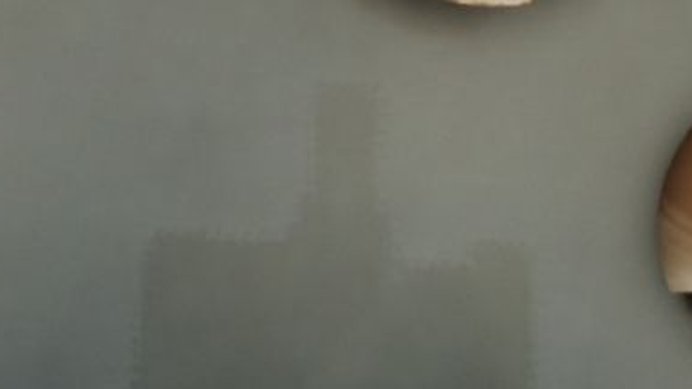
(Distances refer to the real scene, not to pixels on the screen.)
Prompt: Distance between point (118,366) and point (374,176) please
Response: Around 5.9 cm, point to point.

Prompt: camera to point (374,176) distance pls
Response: It's about 15.6 cm away.

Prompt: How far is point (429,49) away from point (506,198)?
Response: Straight line: 3.0 cm.

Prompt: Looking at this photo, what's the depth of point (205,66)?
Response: Point (205,66) sits about 15.5 cm away.

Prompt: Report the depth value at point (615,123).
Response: Approximately 15.6 cm.

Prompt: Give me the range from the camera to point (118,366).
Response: Roughly 15.9 cm.

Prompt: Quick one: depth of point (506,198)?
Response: Its depth is about 15.7 cm.

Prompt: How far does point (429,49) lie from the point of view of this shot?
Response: Around 15.5 cm.

